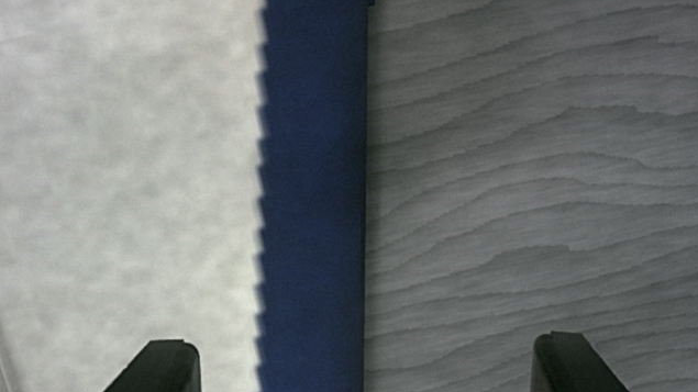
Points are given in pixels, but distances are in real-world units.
the spot at pixel (500, 107) distance from the spot at pixel (283, 103) - 34 mm.
the spot at pixel (20, 99) distance from lens - 170 mm.
lens-to-spot at pixel (347, 118) distance - 180 mm.
the spot at pixel (500, 107) distance from lens - 189 mm.
depth reading for the spot at pixel (283, 103) - 177 mm.
the spot at pixel (26, 323) depth (from camera) - 183 mm.
